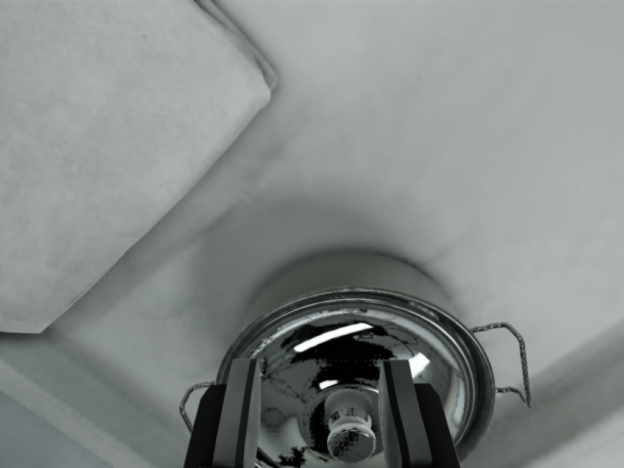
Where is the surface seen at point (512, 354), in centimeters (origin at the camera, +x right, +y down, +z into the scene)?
(8.4, 5.1, 24.8)

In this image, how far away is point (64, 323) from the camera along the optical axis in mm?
244

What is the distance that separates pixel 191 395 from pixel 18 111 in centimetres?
13.9

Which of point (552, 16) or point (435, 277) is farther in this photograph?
point (435, 277)

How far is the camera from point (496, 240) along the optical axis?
224 mm

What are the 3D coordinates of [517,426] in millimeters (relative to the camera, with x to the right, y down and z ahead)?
(89, 83, 255)

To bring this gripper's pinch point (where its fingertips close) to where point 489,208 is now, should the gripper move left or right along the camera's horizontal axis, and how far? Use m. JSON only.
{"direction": "right", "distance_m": 0.063}

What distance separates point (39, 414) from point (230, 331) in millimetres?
80

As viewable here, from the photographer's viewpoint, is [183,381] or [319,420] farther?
[183,381]

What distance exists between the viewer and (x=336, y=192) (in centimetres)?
21.5

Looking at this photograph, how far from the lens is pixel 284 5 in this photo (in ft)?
0.613

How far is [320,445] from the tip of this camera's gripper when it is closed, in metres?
0.060

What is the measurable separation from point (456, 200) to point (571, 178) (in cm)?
4.1

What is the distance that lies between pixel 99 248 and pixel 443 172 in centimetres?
12.5

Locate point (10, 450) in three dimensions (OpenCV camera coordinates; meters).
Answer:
(-0.143, 0.102, 0.279)

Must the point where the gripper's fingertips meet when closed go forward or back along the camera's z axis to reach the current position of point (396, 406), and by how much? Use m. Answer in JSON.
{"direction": "back", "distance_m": 0.023}

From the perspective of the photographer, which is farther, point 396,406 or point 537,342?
point 537,342

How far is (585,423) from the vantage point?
23.5cm

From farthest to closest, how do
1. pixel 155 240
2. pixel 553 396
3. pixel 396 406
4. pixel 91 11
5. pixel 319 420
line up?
pixel 553 396, pixel 155 240, pixel 319 420, pixel 91 11, pixel 396 406

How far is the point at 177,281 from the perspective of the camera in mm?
234

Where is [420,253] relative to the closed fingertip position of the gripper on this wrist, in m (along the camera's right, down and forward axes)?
(0.039, -0.033, 0.065)

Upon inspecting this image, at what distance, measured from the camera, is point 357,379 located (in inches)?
7.78

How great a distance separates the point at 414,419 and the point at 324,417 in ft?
0.247

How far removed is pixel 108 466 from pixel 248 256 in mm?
138

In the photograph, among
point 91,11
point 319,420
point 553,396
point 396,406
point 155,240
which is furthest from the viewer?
point 553,396

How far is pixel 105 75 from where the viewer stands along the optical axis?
0.591 ft

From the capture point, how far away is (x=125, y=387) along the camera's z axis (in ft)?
0.840
